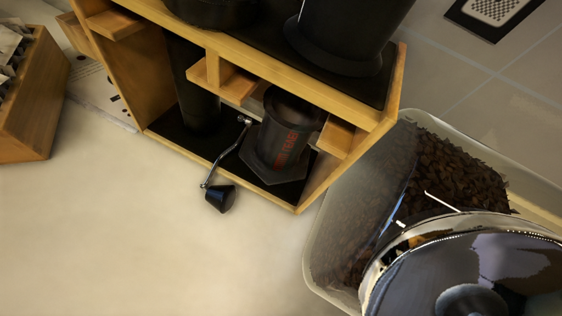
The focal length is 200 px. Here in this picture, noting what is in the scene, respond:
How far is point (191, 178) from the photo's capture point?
277 mm

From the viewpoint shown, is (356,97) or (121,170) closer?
(356,97)

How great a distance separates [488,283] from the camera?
0.340 feet

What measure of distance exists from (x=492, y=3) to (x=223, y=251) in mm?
341

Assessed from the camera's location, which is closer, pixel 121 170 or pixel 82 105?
pixel 121 170

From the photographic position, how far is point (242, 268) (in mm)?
237

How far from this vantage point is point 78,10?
160mm

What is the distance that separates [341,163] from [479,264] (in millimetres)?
96

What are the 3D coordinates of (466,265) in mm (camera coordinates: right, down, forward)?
(96, 55, 104)

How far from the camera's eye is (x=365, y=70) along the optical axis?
0.465 ft

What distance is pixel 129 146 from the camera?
27.9 centimetres

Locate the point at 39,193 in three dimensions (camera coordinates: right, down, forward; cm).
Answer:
(-27.0, 4.0, 22.7)

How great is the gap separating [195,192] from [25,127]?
18.8 centimetres

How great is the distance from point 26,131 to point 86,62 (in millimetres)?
170

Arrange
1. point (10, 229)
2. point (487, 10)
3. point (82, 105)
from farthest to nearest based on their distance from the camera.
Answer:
1. point (82, 105)
2. point (10, 229)
3. point (487, 10)

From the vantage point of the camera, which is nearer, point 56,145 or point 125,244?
point 125,244

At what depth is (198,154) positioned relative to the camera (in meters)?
0.285

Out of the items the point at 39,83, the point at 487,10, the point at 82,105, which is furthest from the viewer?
the point at 82,105

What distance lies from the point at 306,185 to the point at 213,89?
0.181 m

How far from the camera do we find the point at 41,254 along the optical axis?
202 mm

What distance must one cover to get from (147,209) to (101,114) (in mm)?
165

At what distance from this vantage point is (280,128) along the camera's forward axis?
208 millimetres

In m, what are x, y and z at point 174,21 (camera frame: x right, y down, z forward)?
(-0.069, -0.089, 0.132)
